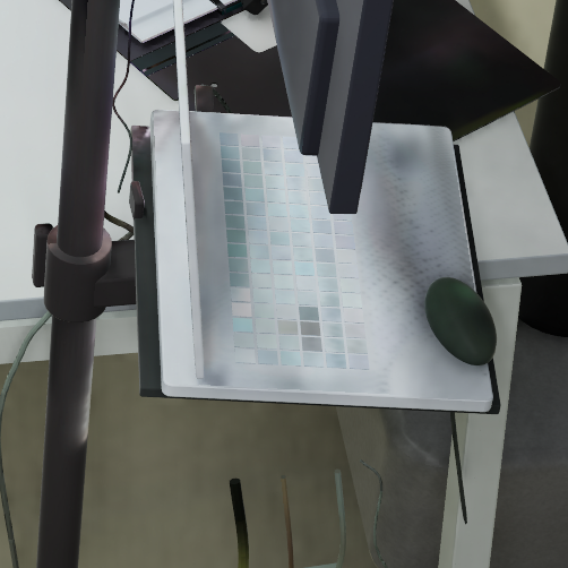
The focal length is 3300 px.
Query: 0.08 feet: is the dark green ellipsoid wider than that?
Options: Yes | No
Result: Yes
